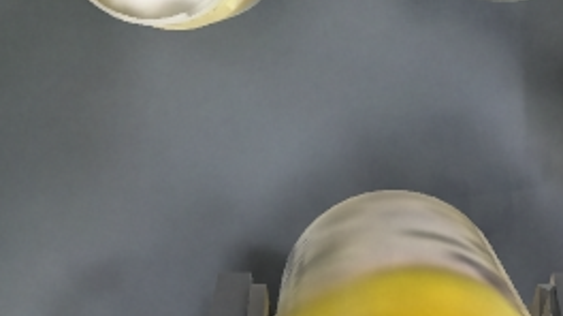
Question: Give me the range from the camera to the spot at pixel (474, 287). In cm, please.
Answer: The depth is 10.0 cm.

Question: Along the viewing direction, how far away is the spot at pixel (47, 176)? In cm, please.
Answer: Close to 24.6 cm.

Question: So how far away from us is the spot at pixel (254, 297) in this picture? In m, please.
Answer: The spot at pixel (254, 297) sits about 0.121 m away.

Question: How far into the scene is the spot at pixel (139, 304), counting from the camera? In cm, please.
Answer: Close to 25.1 cm.

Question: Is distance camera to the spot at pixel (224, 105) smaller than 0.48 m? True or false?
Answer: True.

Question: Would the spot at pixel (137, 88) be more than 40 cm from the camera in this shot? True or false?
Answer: False.

